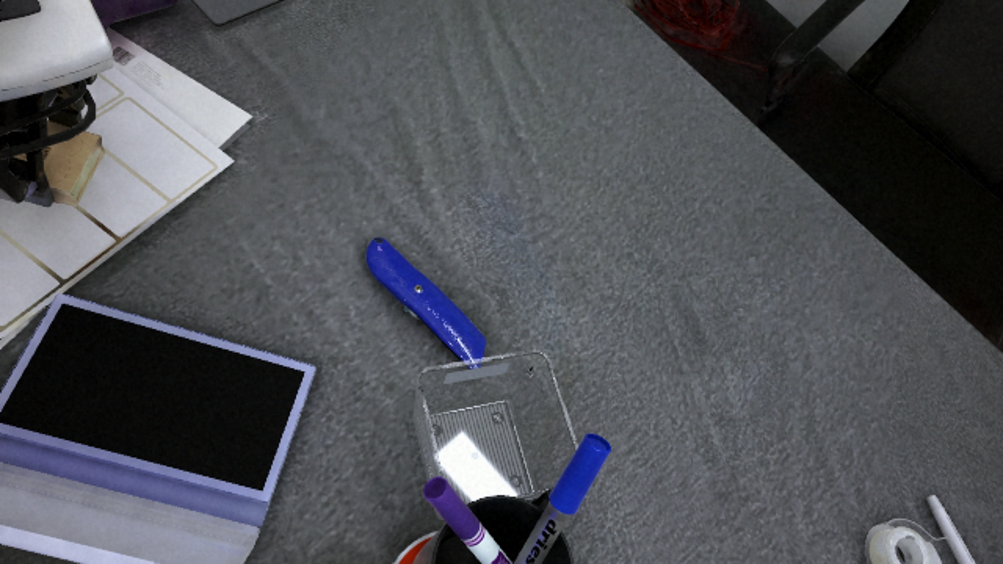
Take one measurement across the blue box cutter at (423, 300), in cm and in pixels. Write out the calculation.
Actual size ≈ 3.4 cm
Edges: (410, 316), (437, 286)
Size in pixels = √((437 - 410)² + (316 - 286)²) = 40 px
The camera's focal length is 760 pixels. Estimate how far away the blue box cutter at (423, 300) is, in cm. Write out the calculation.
Distance = focal length × actual size / size in pixels = 760 × 3.4 / 40 = 64.6 cm
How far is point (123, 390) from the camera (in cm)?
52.9
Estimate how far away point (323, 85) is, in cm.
71.3
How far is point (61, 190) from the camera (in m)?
0.515
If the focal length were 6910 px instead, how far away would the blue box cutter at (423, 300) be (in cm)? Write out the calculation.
Distance = focal length × actual size / size in pixels = 6910 × 3.4 / 40 = 587.4 cm
